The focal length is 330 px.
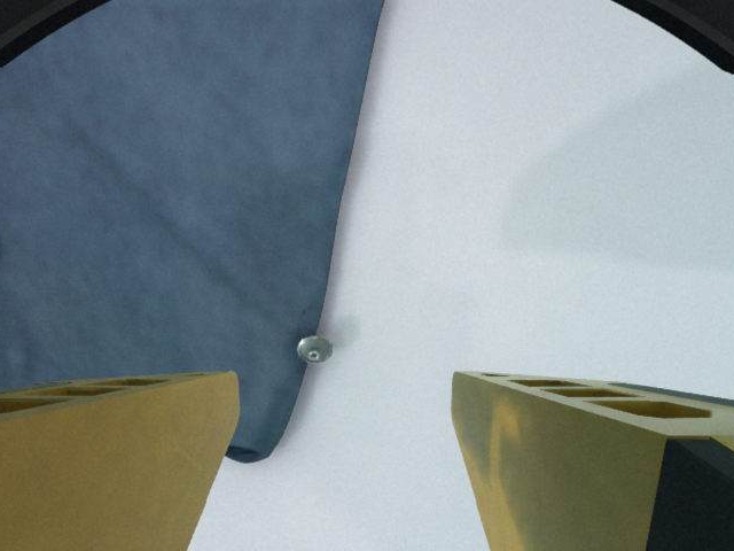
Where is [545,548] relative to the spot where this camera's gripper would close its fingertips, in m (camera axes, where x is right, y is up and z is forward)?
(0.032, -0.007, -0.042)

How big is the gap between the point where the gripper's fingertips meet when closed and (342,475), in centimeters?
13.6

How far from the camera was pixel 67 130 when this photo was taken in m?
0.187

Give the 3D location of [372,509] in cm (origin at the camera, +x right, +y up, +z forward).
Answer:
(0.3, -13.5, 19.3)

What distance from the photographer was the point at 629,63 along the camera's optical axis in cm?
14.9

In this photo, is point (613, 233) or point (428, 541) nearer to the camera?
point (613, 233)

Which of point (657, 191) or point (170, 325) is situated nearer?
point (657, 191)

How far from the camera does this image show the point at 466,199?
0.168 m

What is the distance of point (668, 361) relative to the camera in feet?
0.514

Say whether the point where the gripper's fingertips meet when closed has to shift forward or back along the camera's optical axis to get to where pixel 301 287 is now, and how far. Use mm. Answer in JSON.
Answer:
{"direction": "forward", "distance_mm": 89}

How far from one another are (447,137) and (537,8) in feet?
0.218

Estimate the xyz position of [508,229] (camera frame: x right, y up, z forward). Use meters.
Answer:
(0.069, 0.023, 0.165)

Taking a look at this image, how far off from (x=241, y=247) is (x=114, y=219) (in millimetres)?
80

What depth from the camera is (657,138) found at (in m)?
0.149

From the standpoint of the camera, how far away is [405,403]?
0.602ft

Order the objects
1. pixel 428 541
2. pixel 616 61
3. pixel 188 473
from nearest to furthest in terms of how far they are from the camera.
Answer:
pixel 188 473 < pixel 616 61 < pixel 428 541

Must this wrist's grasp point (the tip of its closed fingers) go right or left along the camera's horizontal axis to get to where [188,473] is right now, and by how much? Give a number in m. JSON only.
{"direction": "left", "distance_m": 0.029}

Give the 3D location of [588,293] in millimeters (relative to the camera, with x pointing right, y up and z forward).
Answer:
(105, -9, 161)

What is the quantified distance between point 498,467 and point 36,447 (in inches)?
2.70

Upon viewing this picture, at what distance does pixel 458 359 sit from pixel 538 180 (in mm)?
97

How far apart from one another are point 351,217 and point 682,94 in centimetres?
15.6

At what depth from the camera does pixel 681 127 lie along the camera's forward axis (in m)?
0.147

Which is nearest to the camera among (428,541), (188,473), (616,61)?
(188,473)

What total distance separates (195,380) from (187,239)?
5.30 inches

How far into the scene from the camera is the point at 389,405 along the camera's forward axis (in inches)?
7.30

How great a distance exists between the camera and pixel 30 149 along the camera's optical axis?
0.632ft

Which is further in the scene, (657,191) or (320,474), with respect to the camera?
(320,474)
